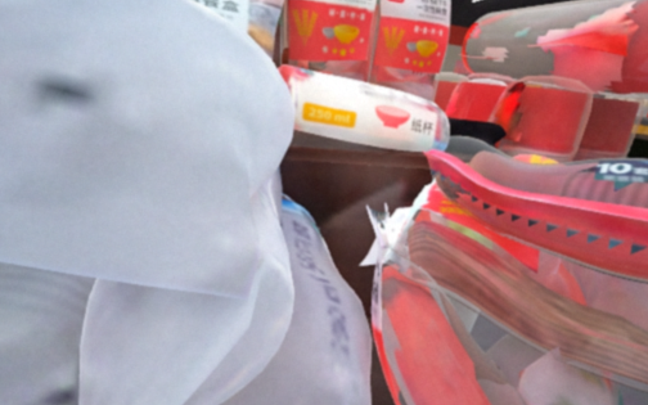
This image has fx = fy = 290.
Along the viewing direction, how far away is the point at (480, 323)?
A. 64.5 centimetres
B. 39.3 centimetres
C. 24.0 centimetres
B
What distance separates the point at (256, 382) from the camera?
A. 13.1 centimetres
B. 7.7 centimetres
A
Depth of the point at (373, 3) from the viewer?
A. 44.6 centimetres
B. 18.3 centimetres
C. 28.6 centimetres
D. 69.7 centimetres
A
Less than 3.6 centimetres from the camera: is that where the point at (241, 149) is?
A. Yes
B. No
B
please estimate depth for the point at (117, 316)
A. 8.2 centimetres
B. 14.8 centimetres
A
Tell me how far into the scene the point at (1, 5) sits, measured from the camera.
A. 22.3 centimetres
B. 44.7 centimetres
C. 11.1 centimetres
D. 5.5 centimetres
D
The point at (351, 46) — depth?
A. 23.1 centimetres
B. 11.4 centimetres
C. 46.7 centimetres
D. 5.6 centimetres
C
